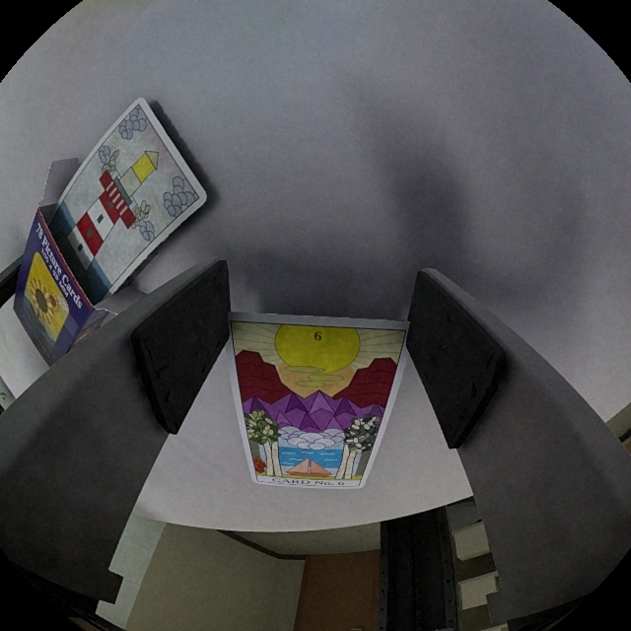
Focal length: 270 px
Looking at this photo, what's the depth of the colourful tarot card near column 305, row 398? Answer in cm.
About 9.1 centimetres
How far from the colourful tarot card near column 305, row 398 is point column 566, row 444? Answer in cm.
About 8.1 centimetres
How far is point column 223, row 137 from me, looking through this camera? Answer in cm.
About 8.0 centimetres
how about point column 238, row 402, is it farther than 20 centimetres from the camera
No
